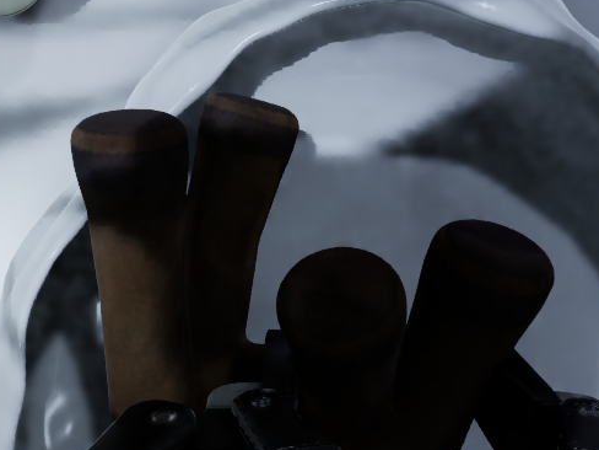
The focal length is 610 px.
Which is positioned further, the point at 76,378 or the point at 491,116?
the point at 491,116

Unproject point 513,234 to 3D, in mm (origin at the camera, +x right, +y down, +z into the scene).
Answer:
(51, 2, 149)

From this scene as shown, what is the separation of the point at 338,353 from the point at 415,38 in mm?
143

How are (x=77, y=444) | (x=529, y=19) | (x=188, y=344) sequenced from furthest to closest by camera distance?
(x=77, y=444)
(x=529, y=19)
(x=188, y=344)

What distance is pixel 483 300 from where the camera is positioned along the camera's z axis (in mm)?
136

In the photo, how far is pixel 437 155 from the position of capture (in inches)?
9.87

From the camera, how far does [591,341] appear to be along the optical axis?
0.882 ft

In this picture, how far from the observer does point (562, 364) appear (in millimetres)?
267

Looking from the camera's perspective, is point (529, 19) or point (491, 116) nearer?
point (529, 19)

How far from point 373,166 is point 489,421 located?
4.89 inches

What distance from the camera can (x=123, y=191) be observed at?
0.465ft

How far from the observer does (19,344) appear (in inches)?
7.06

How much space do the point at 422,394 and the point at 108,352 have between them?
8.5cm

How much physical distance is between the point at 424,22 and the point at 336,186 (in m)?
0.068

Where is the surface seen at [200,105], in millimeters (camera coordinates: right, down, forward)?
(-38, -46, 235)

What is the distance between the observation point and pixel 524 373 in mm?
143

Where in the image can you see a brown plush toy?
(139, 172)

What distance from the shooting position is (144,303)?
0.514 ft
